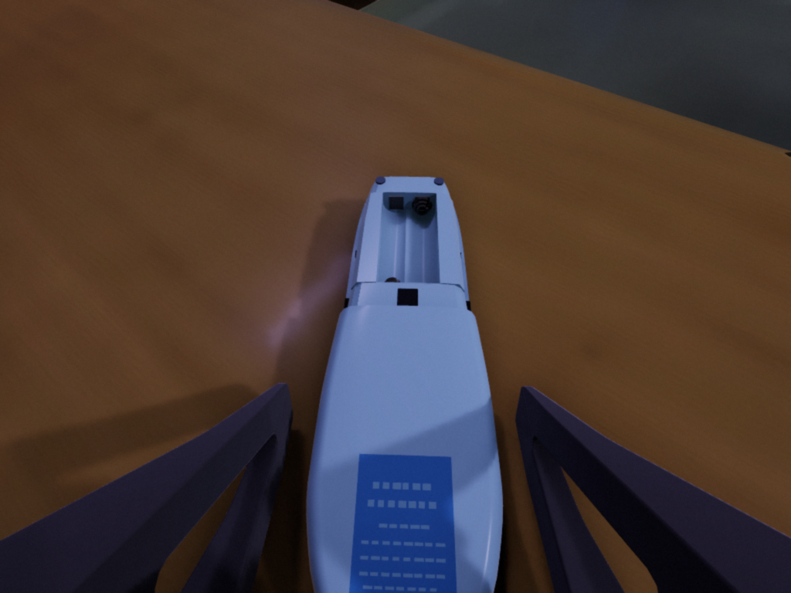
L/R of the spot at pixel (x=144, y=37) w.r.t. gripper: Left
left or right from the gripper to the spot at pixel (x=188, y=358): Left
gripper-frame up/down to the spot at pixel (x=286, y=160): 0.05 meters up
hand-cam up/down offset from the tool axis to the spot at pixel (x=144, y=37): 0.12 meters up
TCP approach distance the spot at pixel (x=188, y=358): 0.02 meters
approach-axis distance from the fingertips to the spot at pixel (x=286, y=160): 0.12 meters
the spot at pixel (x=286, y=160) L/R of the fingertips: Left
